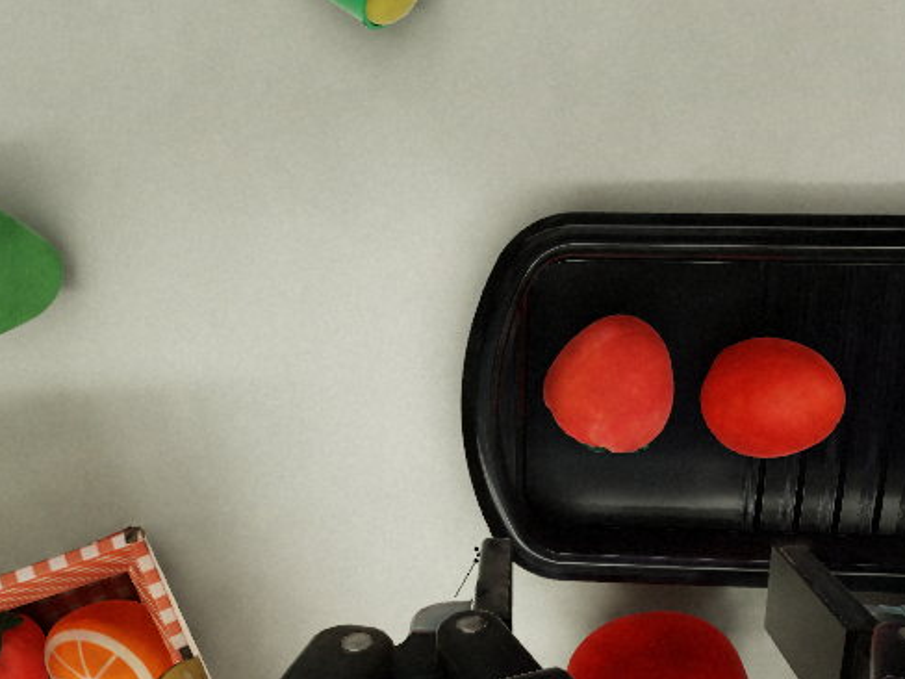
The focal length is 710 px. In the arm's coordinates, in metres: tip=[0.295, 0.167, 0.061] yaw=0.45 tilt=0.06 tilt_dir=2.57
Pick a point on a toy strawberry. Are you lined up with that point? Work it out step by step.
Toy strawberry: pixel (609, 403)
Going straight down, the gripper lands at: (586, 435)
Offset right in the image ≈ 0.004 m
Offset up in the image ≈ 0.024 m
Image right, in the arm's axes = (cos(yaw), sin(yaw)) = (cos(0.45), sin(0.45)) = (0.900, 0.435)
Image up, in the arm's axes = (-sin(yaw), cos(yaw)) = (-0.435, 0.900)
Move = offset right × image right + offset up × image up = 0.004 × (0.900, 0.435) + 0.024 × (-0.435, 0.900) = (-0.007, 0.023) m
New position = tip + move = (0.295, 0.167) + (-0.007, 0.023) = (0.288, 0.190) m
Length of the move = √((-0.007)² + 0.023²) = 0.024 m
Lined up (within 0.02 m)? 0.024 ≥ 0.02, so no
